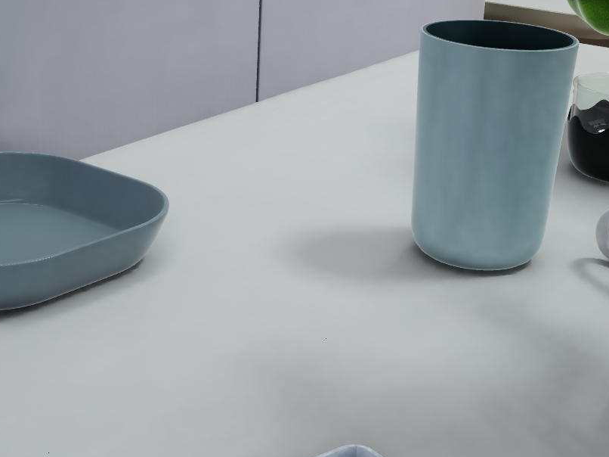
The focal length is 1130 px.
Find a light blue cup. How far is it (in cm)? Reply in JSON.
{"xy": [501, 85], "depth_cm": 48.4}
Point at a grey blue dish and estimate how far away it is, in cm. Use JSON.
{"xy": [47, 227], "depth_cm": 53.8}
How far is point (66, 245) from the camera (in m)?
0.518
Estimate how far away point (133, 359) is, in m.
0.425
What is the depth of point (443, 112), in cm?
49.9
